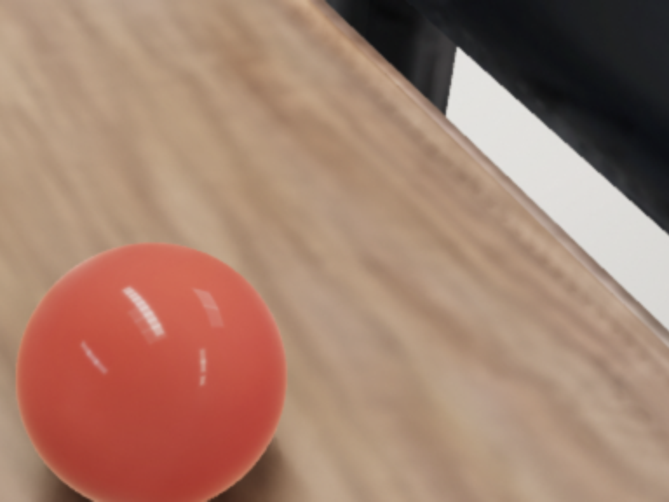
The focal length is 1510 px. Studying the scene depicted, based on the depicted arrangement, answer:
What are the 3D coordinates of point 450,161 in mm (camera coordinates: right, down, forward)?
(27, -21, 348)

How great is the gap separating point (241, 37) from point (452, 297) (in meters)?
0.104

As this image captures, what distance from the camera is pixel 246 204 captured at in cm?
33.0

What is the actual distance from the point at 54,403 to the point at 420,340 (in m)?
0.089

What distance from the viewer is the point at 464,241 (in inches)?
12.88

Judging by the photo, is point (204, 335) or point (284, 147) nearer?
point (204, 335)

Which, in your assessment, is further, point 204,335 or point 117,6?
point 117,6

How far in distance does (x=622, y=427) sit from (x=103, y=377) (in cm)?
10.7

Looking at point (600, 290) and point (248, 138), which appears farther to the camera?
point (248, 138)

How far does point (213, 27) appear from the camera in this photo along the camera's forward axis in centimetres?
38.2

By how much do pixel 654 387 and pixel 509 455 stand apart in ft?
0.121

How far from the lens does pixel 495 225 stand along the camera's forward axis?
332 millimetres

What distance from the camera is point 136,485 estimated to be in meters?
0.241

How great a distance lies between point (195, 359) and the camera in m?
0.237

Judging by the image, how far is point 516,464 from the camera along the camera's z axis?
0.280m

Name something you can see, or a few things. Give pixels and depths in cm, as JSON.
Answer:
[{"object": "red ball", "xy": [147, 419], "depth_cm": 23.5}]

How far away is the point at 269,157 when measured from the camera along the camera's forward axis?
0.343 meters

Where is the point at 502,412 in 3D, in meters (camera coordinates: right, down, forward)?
(0.032, 0.031, 0.289)
